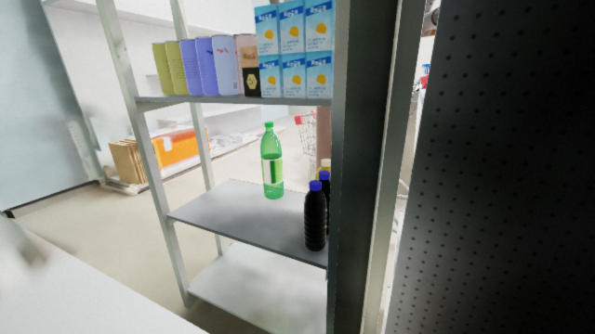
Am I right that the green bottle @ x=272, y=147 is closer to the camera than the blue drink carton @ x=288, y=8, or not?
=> No.
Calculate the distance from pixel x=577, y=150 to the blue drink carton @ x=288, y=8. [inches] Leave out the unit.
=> 19
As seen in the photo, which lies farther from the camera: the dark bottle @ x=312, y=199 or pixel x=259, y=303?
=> pixel x=259, y=303
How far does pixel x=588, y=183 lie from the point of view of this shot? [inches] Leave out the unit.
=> 13
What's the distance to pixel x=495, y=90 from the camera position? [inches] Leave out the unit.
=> 13
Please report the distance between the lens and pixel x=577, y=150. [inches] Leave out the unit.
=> 12
